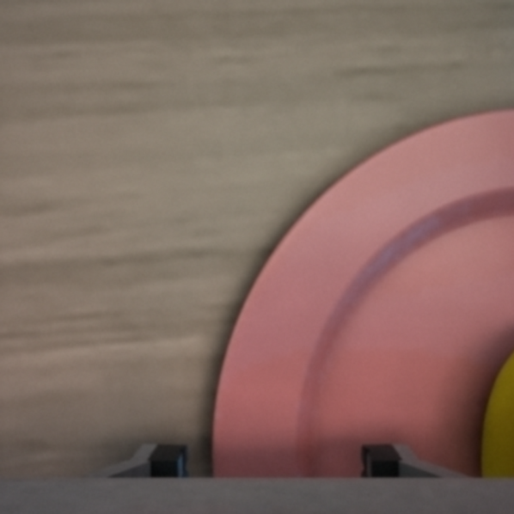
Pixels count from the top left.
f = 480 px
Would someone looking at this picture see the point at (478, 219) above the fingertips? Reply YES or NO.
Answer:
YES
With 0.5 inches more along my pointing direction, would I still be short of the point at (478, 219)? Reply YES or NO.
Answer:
YES
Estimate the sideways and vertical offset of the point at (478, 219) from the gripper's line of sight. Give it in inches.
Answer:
3.1 inches to the right; 3.4 inches up
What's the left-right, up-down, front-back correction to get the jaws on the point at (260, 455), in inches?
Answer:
0.2 inches to the left; 0.0 inches up; 0.3 inches forward
